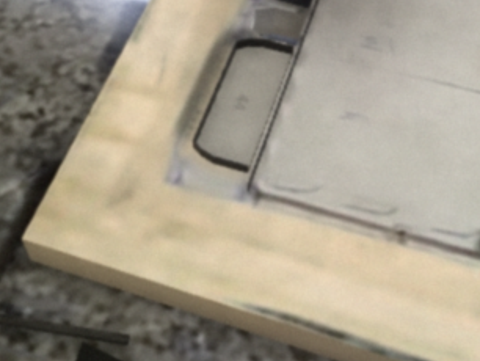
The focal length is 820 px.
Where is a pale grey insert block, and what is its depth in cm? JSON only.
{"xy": [223, 132], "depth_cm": 34.6}
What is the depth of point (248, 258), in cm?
31.2
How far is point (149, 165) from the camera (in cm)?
33.7
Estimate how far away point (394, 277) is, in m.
0.307
